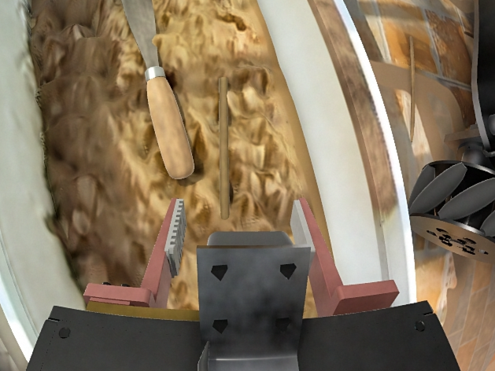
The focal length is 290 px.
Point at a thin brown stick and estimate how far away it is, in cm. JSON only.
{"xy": [222, 101], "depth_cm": 20.6}
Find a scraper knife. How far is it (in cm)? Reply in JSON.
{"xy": [178, 158], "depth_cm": 19.0}
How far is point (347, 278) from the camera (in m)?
0.200
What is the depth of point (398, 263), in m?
0.142
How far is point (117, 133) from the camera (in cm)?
19.9
